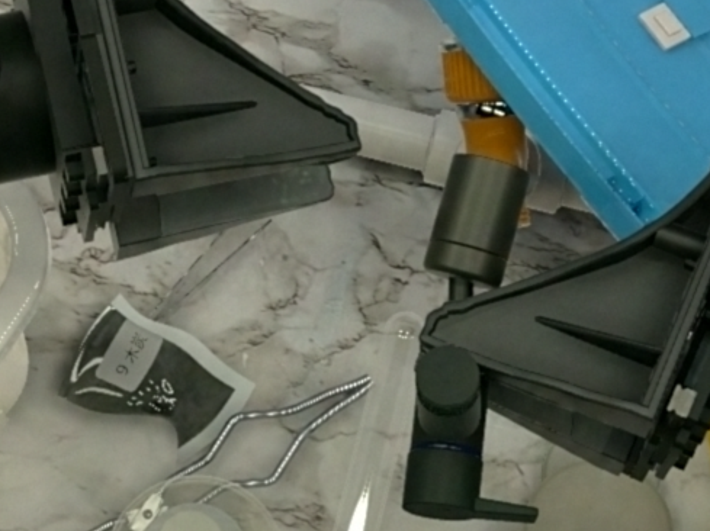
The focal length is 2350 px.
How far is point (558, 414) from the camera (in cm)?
79.4
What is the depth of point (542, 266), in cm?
107.7
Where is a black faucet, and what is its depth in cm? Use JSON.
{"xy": [440, 405], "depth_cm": 72.5}
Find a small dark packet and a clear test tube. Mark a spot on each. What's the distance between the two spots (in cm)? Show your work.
Small dark packet: pixel (99, 376), depth ≈ 105.0 cm
Clear test tube: pixel (382, 453), depth ≈ 103.9 cm
Gap in the image plane ≈ 13.0 cm
Depth gap = 105.0 - 103.9 = 1.1 cm
Distance = √(gap in the image plane² + depth gap²) = √(13.0² + 1.1²) = 13.0 cm
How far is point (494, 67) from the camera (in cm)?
92.3
